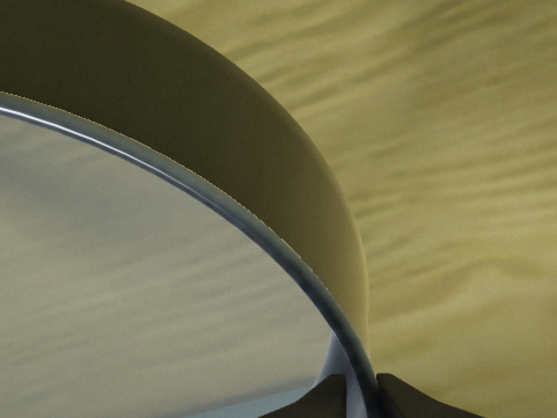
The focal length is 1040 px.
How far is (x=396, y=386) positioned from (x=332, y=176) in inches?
1.53

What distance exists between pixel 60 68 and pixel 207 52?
0.031m

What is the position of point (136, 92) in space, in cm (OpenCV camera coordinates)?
(-2.0, -1.7, 15.0)

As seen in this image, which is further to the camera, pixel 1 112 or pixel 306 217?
pixel 306 217

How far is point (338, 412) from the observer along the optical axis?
0.148 m

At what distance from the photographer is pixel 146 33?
0.164 metres

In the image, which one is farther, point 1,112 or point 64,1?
point 64,1

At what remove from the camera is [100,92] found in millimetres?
146

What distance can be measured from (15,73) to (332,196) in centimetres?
6.2

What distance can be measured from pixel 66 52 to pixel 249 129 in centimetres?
3.1

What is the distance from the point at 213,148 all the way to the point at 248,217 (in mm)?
14

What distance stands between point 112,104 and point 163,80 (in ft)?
0.045

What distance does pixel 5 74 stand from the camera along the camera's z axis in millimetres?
141

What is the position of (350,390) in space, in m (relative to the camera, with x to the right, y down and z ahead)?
(0.015, 0.037, 0.209)

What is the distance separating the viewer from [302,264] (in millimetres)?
148

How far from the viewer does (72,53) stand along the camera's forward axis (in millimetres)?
150

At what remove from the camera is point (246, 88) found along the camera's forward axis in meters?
0.172

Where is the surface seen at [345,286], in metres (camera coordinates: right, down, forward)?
(0.011, 0.013, 0.169)

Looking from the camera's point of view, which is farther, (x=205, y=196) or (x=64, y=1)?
(x=64, y=1)

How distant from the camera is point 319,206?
0.171 meters

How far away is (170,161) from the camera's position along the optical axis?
0.139 metres
